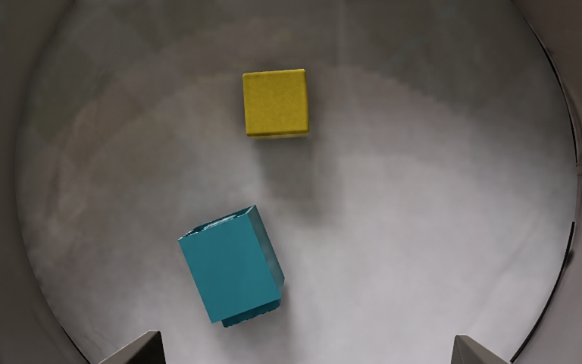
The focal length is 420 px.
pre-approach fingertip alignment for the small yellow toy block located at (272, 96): left 2cm, up 5cm
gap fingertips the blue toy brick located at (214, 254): 8cm
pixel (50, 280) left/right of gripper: left
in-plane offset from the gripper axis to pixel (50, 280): left 13cm, down 4cm
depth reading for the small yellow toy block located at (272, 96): 18cm
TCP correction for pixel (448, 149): right 7cm, up 2cm
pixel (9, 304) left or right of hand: left
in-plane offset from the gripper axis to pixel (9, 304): left 13cm, down 4cm
